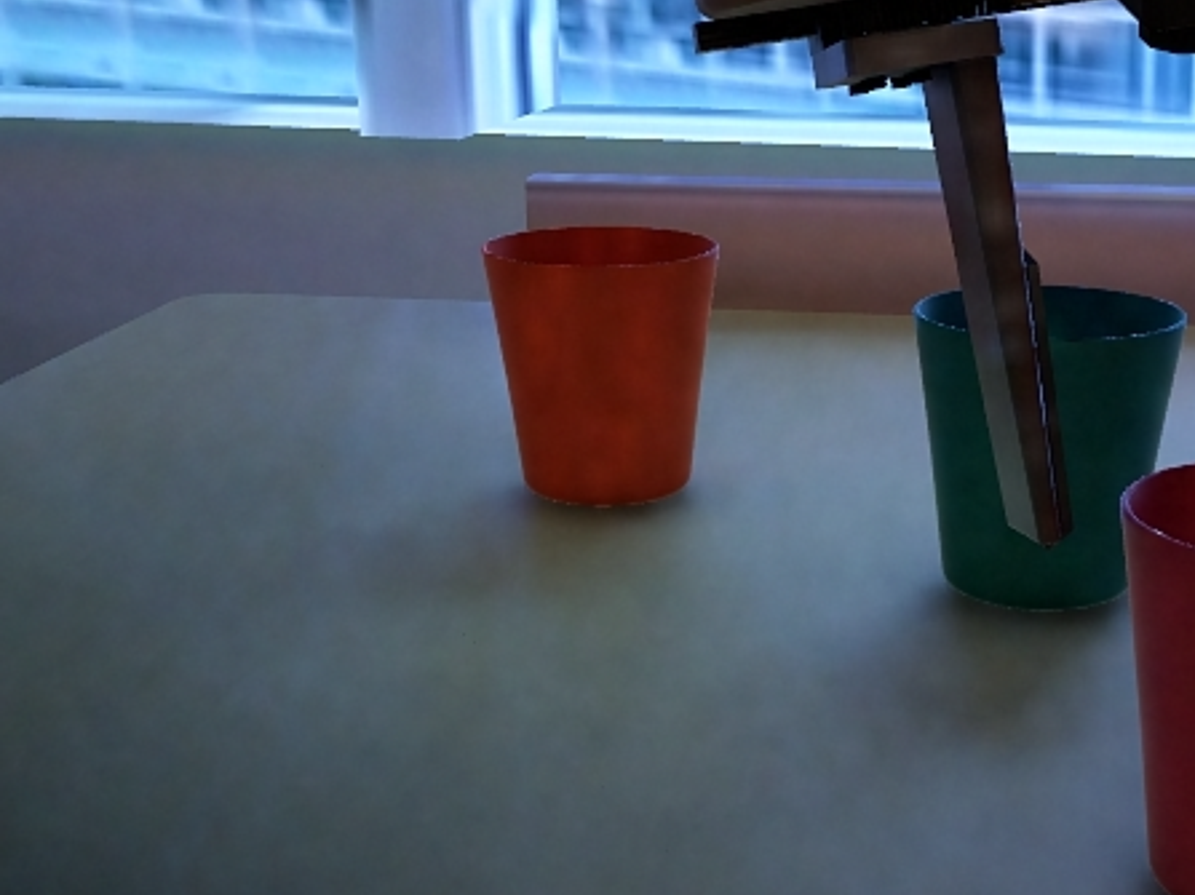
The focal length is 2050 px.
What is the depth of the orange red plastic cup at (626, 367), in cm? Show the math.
Real span ≈ 6.3 cm
Edge pixels: (505, 367), (703, 367)
Span in pixels = 703 - 505 = 198 px
Distance = focal length × real span / span in pixels = 2050 × 6.3 / 198 = 65.2 cm
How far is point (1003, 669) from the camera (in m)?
0.534
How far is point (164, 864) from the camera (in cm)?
42.4
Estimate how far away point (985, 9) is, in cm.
35.8
